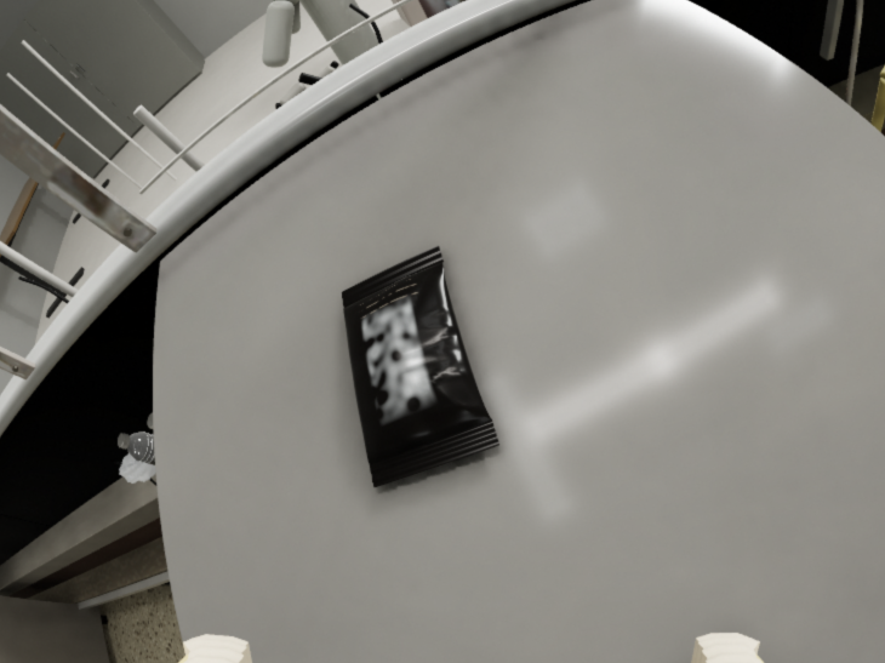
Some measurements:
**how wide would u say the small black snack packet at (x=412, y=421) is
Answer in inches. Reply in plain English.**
The small black snack packet at (x=412, y=421) is roughly 2.5 inches across.

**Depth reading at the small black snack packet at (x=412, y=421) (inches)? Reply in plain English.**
From the lens, the small black snack packet at (x=412, y=421) is about 8.5 inches away.

